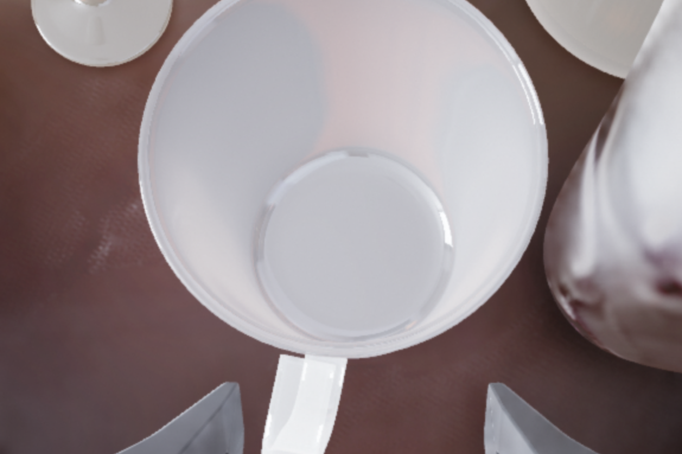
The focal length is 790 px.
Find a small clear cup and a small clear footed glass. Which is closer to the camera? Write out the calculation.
Small clear cup: at (279, 144), depth ≈ 20.5 cm
Small clear footed glass: at (81, 0), depth ≈ 22.8 cm
Compare the depths: 20.5 < 22.8
Closer to the camera: small clear cup
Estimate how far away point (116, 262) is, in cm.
22.6
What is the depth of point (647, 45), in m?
0.109
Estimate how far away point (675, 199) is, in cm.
9.6
